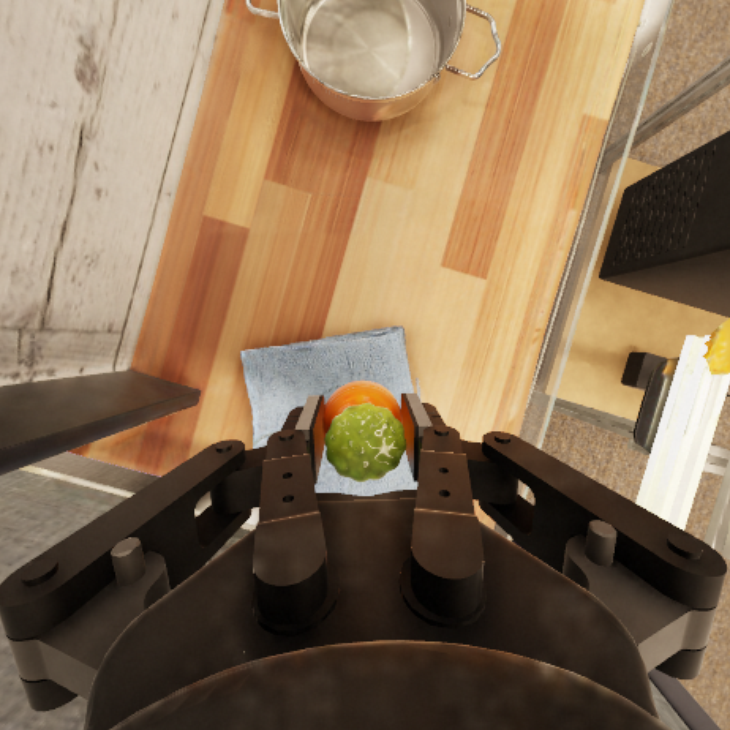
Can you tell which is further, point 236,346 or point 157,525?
point 236,346

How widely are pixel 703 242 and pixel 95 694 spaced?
0.59 metres

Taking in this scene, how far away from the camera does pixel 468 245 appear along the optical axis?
211mm

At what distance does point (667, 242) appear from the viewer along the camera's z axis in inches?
17.38

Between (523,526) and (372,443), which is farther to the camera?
(372,443)

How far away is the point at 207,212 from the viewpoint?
20.5cm

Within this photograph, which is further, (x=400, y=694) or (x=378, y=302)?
(x=378, y=302)

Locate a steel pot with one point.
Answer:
(380, 54)

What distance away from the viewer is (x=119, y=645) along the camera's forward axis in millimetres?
55

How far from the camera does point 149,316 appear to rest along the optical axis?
210mm

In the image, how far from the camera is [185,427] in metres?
0.22

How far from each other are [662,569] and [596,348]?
620mm

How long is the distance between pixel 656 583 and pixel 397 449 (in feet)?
0.24

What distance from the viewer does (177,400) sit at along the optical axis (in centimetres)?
19.0

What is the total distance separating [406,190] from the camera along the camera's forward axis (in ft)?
0.68

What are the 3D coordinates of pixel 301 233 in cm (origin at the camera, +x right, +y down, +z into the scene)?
(-3.9, -8.2, 20.7)

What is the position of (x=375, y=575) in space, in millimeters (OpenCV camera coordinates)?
(2, 38, 65)

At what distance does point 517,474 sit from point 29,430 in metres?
0.15
